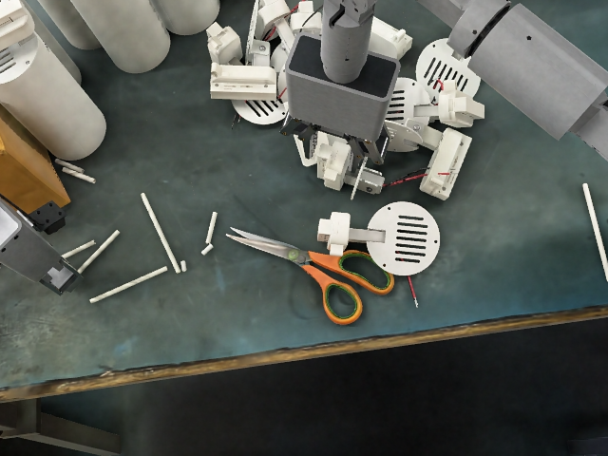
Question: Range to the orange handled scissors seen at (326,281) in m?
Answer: Its depth is about 0.926 metres.

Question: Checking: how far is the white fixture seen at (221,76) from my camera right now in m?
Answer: Approximately 0.975 metres.

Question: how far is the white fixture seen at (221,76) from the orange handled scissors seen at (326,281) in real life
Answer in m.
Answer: ~0.277 metres

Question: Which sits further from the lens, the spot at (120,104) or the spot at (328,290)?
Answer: That would be the spot at (120,104).

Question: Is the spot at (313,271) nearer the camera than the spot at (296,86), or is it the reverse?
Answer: The spot at (296,86) is closest.

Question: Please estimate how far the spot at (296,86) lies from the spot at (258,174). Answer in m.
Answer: 0.274 metres or so.

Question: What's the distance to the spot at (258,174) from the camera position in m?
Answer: Estimated at 1.000 metres.

